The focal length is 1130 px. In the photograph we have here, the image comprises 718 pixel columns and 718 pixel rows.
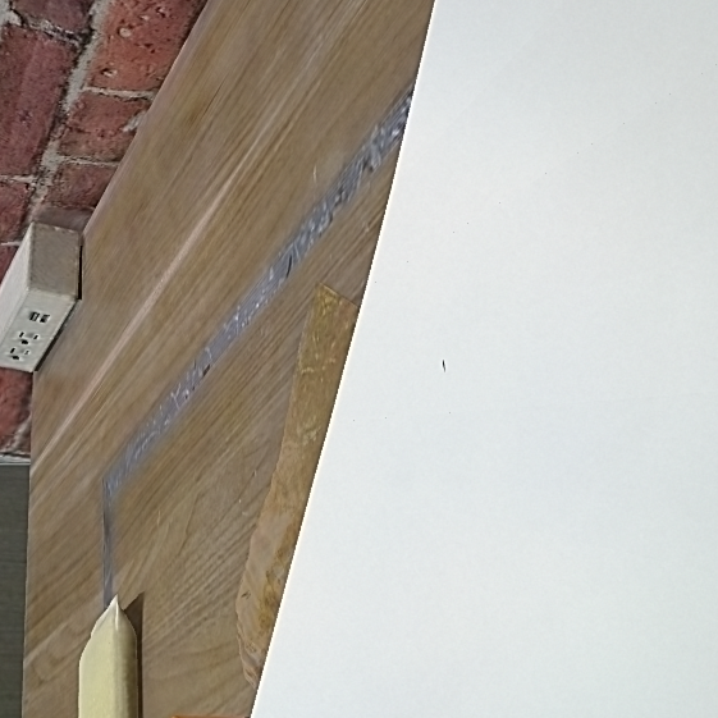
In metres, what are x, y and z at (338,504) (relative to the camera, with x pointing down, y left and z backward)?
(0.043, 0.006, -0.333)

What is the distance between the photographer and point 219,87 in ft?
2.387

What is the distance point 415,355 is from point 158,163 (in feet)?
1.824

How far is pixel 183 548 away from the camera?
0.662 m

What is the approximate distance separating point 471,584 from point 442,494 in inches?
1.01

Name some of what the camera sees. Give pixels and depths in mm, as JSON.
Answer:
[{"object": "white box", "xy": [19, 309], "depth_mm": 951}]

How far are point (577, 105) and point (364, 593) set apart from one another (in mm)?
142

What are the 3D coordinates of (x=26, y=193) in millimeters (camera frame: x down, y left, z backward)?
(-146, 294, -985)

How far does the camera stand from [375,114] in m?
0.531

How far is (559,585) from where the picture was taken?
9.57 inches

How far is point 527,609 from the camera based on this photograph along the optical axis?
9.89 inches

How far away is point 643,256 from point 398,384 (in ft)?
0.314

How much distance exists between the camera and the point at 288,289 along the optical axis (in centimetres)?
58.7

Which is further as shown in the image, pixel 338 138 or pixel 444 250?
pixel 338 138

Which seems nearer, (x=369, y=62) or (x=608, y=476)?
(x=608, y=476)

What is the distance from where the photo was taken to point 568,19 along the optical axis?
0.268 m

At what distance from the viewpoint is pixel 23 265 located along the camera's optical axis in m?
0.955
